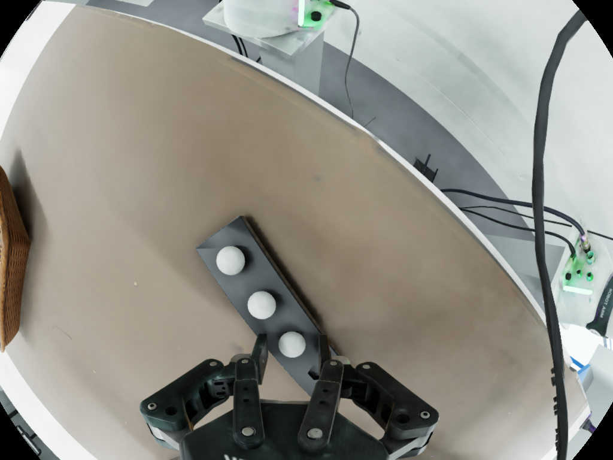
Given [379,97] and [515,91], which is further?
[379,97]

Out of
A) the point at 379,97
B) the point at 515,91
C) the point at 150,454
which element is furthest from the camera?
the point at 379,97

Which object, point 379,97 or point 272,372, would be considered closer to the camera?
point 272,372

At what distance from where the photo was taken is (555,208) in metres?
0.644

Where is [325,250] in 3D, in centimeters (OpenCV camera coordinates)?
(1.4, 1.5, 17.7)

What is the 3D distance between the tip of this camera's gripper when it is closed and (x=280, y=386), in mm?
57

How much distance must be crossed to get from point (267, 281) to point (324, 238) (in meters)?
0.051

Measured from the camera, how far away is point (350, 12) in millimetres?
606

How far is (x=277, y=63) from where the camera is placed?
1.368 feet

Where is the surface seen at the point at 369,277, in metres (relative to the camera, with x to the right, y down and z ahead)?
(0.048, 0.036, 0.178)

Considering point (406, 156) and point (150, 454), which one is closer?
point (150, 454)

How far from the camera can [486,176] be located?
901 millimetres

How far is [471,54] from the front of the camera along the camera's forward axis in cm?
46.2

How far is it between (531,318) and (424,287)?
177 millimetres

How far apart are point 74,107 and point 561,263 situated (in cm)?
84.9

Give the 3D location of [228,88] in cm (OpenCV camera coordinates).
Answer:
(-6.4, -11.5, 16.7)

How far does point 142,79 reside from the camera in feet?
0.541

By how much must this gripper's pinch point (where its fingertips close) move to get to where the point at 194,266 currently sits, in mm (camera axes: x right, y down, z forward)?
(-79, -58, 7)

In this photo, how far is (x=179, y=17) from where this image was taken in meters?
0.837

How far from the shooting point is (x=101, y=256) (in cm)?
17.7

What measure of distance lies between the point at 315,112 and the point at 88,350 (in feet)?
1.195

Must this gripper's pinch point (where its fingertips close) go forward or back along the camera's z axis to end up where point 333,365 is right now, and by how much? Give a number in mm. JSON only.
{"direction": "back", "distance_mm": 48}

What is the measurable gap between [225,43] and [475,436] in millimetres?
1489

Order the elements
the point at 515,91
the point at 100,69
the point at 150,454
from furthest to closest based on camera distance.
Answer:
the point at 515,91
the point at 150,454
the point at 100,69

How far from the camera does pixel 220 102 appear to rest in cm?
16.8

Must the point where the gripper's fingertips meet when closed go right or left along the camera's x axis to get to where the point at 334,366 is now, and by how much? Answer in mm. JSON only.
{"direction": "right", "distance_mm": 26}

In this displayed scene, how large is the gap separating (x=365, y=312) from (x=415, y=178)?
0.371 feet
